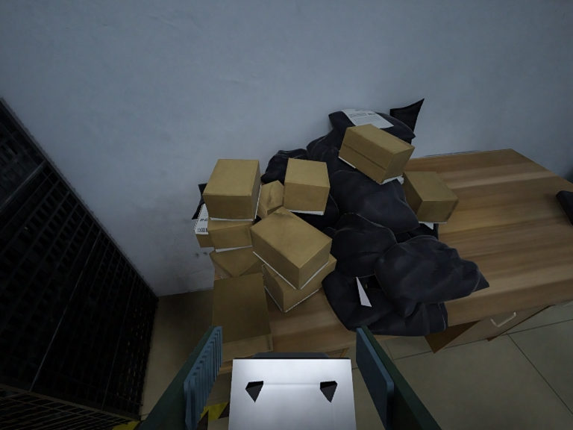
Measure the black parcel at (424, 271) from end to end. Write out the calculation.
Actual size ≈ 16.5 cm
Opposite edges: (381, 287), (462, 259)
Size in pixels = √((462 - 381)² + (287 - 259)²) = 86 px
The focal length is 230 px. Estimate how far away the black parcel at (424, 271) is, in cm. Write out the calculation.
Distance = focal length · actual size / size in pixels = 230 · 16.5 / 86 = 44.1 cm
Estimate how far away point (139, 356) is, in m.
0.989
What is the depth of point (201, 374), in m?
0.112
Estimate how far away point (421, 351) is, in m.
1.089
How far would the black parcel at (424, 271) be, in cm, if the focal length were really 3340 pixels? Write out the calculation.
Distance = focal length · actual size / size in pixels = 3340 · 16.5 / 86 = 640.8 cm
